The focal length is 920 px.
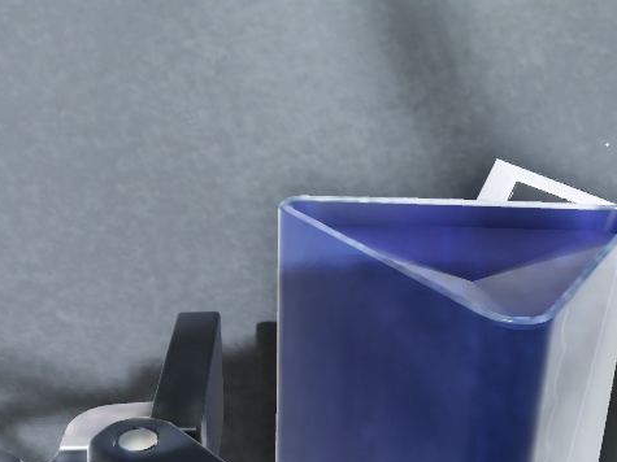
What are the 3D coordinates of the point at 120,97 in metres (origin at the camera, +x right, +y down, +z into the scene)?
(-0.040, -0.028, 0.193)

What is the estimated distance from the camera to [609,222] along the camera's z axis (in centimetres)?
18.3

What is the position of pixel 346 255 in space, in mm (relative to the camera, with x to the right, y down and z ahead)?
(7, 4, 160)

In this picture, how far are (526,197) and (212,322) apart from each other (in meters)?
0.072

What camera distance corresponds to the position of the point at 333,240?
16.3 cm

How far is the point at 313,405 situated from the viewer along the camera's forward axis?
17.9 centimetres

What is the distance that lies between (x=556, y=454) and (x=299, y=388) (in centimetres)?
5.1

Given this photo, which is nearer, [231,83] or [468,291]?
[468,291]

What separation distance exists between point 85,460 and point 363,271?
0.059 metres

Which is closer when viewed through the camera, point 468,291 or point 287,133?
point 468,291

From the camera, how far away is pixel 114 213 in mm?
202

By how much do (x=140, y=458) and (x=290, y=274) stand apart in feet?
0.239

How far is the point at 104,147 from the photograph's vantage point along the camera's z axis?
7.75 inches

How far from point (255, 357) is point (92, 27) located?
0.271ft

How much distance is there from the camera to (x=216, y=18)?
187 millimetres

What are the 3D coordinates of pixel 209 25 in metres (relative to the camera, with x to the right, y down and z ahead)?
(-0.020, -0.042, 0.188)

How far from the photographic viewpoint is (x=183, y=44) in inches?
7.45

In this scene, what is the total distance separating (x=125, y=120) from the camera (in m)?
0.195

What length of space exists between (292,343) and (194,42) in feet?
0.213

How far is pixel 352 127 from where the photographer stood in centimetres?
19.6
